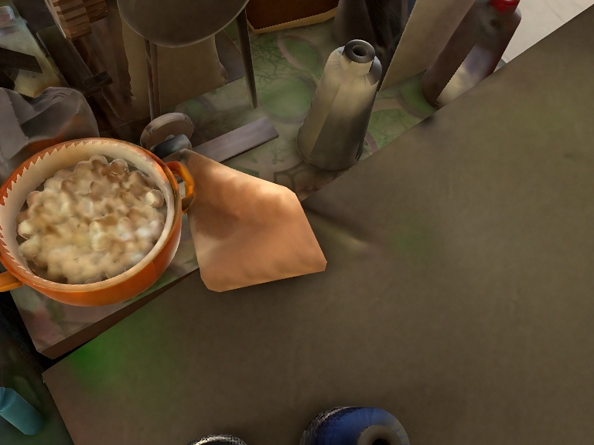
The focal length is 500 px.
Check whether the distance from the camera to the orange food container seen at (160, 259) is below 47cm. Answer yes or no.
yes
Guess how far the teal blue cylinder seen at (11, 400) is from the lens. Answer in centimeters.
36.9
Which is the more faraway one, point (172, 351) or point (216, 137)?
point (216, 137)
Estimate the distance from the camera to the tapered cylinder seen at (338, 96). Answer in centimeters.
39.4
